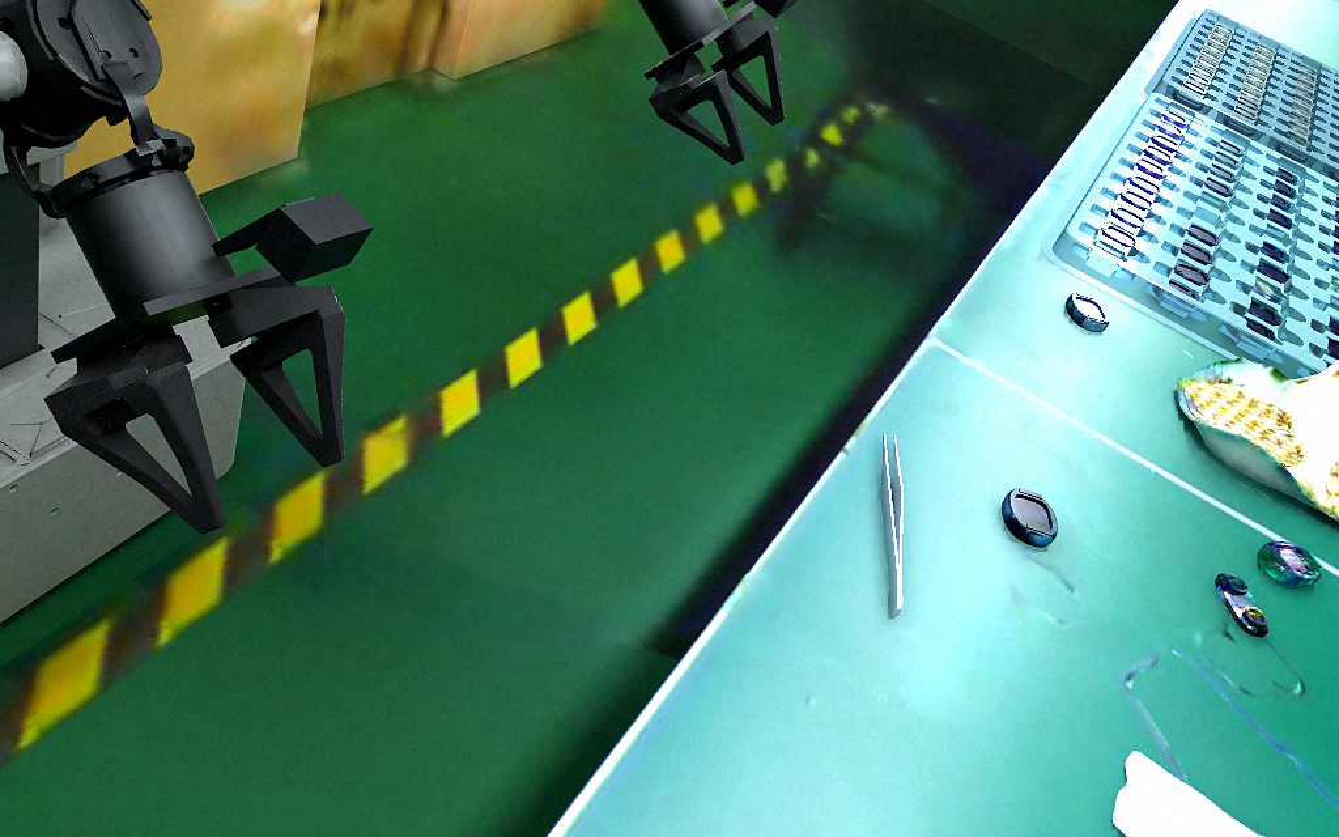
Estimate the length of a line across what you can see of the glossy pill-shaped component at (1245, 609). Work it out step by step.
Real span ≈ 3.5 cm
Edge pixels: (1222, 572), (1261, 636)
Span in the image = √((1261 − 1222)² + (636 − 572)²) = 75 px
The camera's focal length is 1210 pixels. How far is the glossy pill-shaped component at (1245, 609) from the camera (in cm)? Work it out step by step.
Depth = focal length × real span ÷ span in the image = 1210 × 3.5 ÷ 75 = 56.5 cm
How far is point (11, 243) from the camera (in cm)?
111.2
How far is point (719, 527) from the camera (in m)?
1.734
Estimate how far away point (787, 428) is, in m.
1.976
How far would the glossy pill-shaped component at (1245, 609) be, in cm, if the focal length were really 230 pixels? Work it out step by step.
Depth = focal length × real span ÷ span in the image = 230 × 3.5 ÷ 75 = 10.7 cm
